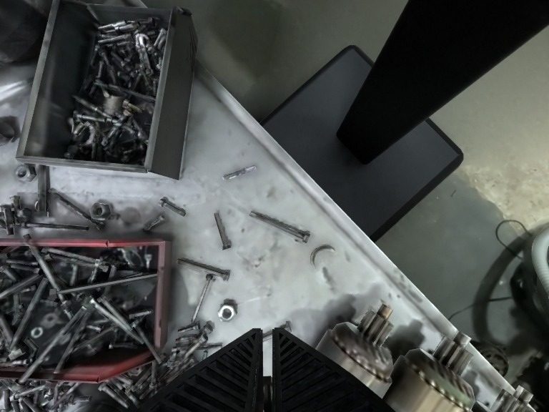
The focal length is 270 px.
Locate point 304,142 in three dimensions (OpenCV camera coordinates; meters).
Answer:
(0.103, -0.214, 0.917)

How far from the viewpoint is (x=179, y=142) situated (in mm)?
258

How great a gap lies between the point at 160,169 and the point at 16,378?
7.07 inches

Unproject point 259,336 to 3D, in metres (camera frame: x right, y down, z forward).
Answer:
(-0.005, 0.040, 0.084)

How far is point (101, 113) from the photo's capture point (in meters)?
0.243

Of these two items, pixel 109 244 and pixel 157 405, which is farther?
pixel 109 244

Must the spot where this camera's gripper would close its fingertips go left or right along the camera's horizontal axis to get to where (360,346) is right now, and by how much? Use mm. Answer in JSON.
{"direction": "right", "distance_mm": 67}

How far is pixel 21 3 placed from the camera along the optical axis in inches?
8.31

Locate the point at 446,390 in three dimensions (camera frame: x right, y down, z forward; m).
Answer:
(0.124, 0.132, 0.195)

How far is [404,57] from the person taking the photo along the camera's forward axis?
17.50 inches

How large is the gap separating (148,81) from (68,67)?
63 mm

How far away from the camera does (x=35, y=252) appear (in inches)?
8.10

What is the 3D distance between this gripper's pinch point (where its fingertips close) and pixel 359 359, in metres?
0.142

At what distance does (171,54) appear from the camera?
0.220m

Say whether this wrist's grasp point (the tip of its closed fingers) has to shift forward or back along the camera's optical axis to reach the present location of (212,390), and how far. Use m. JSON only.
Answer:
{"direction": "back", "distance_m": 0.025}

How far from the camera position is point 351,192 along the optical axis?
0.897 meters

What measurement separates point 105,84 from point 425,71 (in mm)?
448

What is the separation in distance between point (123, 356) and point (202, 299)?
0.244 ft

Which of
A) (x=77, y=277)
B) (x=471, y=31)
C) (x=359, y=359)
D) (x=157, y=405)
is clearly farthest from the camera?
(x=471, y=31)

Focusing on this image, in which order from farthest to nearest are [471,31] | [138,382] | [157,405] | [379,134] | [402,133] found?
1. [379,134]
2. [402,133]
3. [471,31]
4. [138,382]
5. [157,405]

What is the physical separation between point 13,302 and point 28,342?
3.2cm

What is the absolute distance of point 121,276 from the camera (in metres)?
0.241

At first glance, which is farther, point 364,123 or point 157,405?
point 364,123

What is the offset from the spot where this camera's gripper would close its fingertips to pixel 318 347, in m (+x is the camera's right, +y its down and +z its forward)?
(0.038, 0.064, 0.136)

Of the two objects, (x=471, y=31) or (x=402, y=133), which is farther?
(x=402, y=133)

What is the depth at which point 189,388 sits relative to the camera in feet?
0.204

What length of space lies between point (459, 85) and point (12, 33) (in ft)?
1.706
